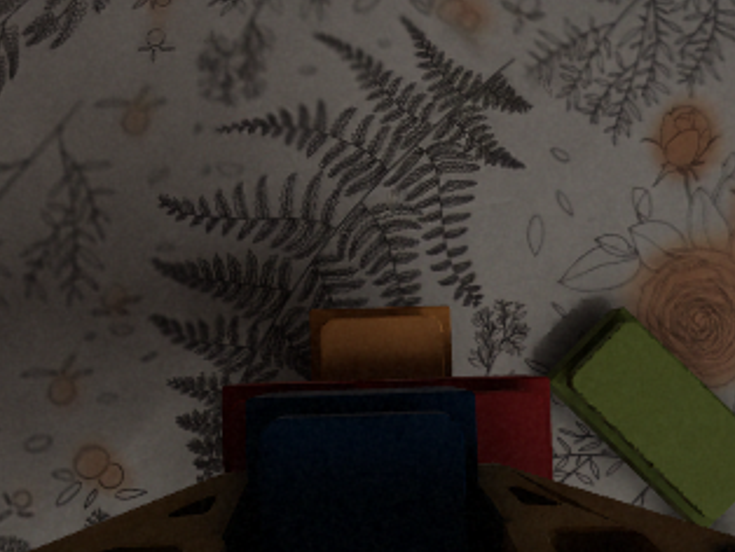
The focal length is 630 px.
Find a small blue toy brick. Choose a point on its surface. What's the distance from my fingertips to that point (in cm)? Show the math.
Where the fingertips would meet: at (364, 496), depth ~ 9.8 cm
Small blue toy brick: at (403, 527), depth ~ 8.1 cm
Forward = object depth - fingertip depth = 8.1 - 9.8 = -1.7 cm
Right of the fingertips ~ 0.5 cm
Down from the fingertips ~ 0.0 cm
Distance = sqrt(forward**2 + right**2 + down**2) = sqrt((-1.7)**2 + 0.5**2 + 0.0**2) = 1.8 cm
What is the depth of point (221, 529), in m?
0.077
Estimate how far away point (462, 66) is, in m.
0.202
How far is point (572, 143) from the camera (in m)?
0.201
